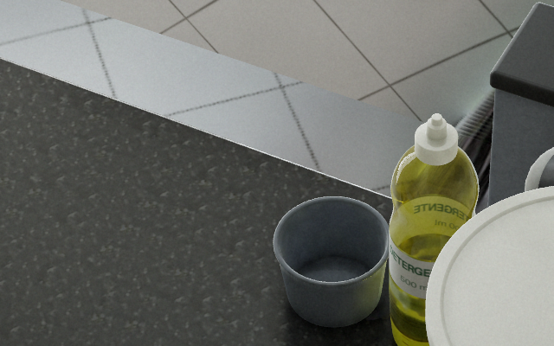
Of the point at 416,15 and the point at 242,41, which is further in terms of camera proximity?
the point at 242,41

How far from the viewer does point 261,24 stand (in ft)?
10.540

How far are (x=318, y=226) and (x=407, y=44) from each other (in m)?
1.762

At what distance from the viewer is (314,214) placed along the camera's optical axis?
4.322ft

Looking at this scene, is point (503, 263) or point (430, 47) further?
point (430, 47)

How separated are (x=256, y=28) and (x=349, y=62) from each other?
0.197m

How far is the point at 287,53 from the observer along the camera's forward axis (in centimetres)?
323.2

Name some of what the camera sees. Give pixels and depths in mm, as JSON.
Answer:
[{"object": "grey plastic pot", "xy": [308, 240], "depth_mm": 1332}]

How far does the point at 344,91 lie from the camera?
322.6 centimetres

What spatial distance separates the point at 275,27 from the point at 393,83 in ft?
0.819

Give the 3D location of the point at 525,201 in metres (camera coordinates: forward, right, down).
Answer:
(1.114, 0.163, 0.019)

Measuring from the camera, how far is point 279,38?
3.215 meters

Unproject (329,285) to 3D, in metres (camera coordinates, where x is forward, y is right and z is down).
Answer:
(1.252, 0.039, 0.083)

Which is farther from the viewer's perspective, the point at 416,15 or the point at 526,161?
the point at 416,15

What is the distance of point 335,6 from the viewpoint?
3.080 m

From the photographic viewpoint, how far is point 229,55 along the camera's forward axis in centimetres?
332.1

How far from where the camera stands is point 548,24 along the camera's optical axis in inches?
60.22

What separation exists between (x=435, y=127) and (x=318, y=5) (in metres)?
1.996
